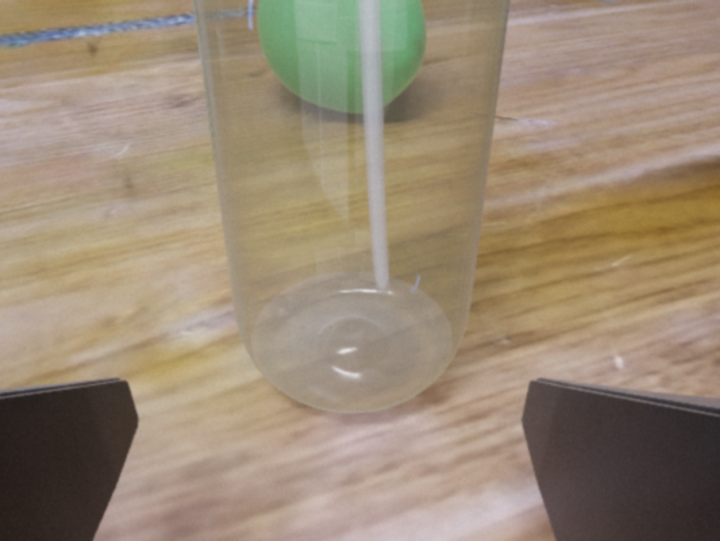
(1) Report the depth value at the surface at (79, 104). Measure in millimetres.
Solution: approximately 299 millimetres
(2) Depth to the surface at (172, 334), please. Measure in millimetres.
Solution: approximately 179 millimetres
(3) I want to know how far the surface at (149, 190) is from the clear spray bottle @ (354, 121). Measure in millimetres.
Solution: approximately 156 millimetres
(4) Between the surface at (97, 295) and the surface at (550, 202), what's the distance? Measure in millimetres.
Solution: approximately 156 millimetres
